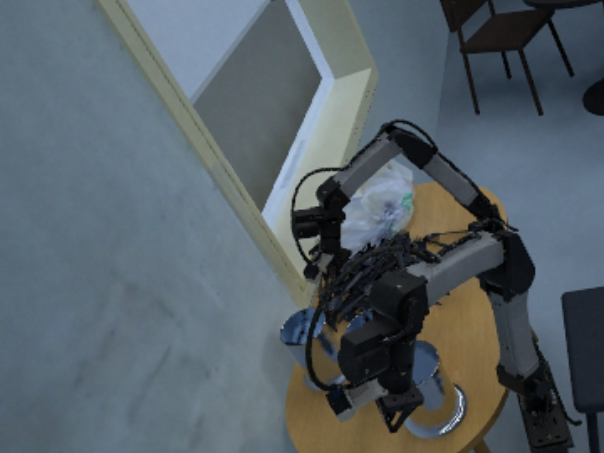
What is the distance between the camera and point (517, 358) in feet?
3.63

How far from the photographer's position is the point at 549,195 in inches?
113.65

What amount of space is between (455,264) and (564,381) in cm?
142.2

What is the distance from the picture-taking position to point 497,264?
3.260 feet

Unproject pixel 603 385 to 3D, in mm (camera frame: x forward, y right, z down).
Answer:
(1516, 783, 412)

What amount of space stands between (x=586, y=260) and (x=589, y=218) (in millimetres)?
270

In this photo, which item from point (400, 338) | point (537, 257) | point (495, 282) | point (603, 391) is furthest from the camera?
point (537, 257)

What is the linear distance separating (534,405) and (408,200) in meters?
0.90

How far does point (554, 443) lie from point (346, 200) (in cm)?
72.6

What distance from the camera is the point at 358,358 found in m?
0.88

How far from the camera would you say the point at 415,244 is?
6.030ft

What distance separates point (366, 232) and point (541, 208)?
53.44 inches

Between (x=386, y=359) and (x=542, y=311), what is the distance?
66.90 inches

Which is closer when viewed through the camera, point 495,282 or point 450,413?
point 495,282

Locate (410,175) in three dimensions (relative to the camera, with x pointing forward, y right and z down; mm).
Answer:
(2044, 369, -174)

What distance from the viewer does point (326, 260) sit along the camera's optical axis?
61.89 inches

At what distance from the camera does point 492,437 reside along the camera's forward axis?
205.9 cm

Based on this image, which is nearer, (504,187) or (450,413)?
(450,413)

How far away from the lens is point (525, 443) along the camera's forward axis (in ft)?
6.50

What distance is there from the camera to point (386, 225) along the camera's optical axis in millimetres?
1897

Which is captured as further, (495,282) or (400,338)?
(495,282)

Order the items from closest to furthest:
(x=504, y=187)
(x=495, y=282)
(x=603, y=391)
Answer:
(x=495, y=282)
(x=603, y=391)
(x=504, y=187)

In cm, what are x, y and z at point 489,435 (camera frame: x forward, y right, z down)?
(207.0, 65.5, 73.1)
